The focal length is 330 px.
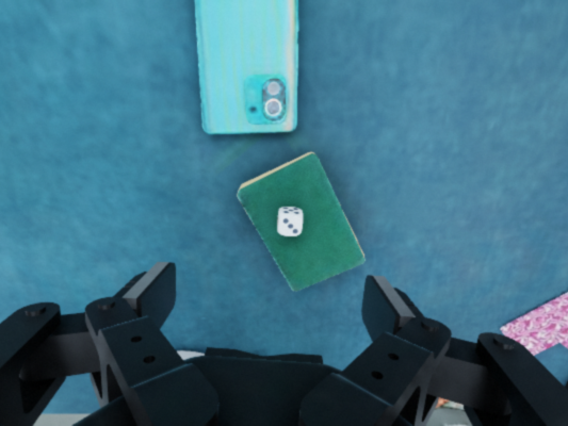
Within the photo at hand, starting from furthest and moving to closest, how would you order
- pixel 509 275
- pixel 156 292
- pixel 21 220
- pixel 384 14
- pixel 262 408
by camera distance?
pixel 509 275 → pixel 21 220 → pixel 384 14 → pixel 156 292 → pixel 262 408

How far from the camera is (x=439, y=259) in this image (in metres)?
0.31

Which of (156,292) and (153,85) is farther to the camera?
(153,85)

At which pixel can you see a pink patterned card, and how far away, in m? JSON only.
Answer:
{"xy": [529, 333], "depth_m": 0.342}

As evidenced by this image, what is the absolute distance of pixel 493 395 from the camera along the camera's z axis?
0.312 feet

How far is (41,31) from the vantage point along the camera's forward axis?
0.22 metres

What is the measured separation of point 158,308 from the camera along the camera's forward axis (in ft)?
0.41

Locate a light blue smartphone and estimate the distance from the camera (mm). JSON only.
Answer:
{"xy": [242, 49], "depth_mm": 223}

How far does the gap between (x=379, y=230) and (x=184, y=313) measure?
0.664ft

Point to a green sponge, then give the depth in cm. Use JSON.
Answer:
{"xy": [313, 252], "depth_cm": 26.5}

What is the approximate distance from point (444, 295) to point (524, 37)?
22.0cm

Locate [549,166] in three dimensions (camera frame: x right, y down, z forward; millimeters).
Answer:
(215, -38, 277)

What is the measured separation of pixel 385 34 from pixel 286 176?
121mm

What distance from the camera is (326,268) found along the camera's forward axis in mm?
272

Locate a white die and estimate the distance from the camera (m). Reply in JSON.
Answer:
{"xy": [285, 225], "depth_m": 0.236}

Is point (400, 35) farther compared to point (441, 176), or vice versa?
point (441, 176)

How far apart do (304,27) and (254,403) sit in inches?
9.19

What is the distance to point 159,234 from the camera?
0.28 metres

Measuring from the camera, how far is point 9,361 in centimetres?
7.3

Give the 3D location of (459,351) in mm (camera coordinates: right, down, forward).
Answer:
(52, 42, 100)

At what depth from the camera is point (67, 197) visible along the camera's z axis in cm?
26.6
